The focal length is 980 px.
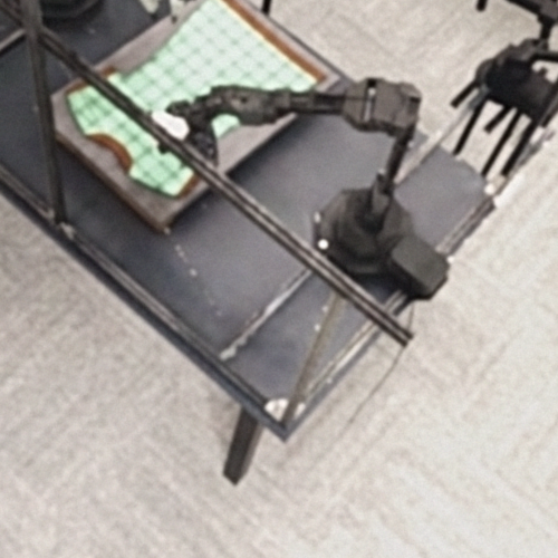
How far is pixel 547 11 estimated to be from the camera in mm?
2072

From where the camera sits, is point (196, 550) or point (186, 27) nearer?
point (186, 27)

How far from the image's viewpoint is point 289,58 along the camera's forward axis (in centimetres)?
217.2

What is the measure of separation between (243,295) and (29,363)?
0.905 metres

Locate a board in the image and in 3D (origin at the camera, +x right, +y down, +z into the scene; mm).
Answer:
(68, 130), at (-434, -308, 2016)

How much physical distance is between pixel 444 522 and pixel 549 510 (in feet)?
0.982

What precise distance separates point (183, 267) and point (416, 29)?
1.737m

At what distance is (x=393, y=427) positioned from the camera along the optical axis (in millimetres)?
2697

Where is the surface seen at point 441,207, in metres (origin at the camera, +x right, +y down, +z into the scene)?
(0.360, -0.160, 2.155)

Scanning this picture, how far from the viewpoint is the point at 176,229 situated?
2.042 metres

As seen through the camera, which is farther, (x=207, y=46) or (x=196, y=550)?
(x=196, y=550)

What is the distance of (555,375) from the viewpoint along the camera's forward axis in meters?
2.834

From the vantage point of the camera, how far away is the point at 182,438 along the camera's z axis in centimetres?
260.7

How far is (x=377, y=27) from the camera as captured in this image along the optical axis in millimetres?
3346

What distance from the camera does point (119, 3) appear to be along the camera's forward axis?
2293mm

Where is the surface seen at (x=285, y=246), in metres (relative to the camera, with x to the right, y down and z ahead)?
(0.009, -0.047, 1.371)

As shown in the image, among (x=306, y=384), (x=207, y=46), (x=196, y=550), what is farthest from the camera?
(x=196, y=550)

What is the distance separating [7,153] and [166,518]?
102.0 centimetres
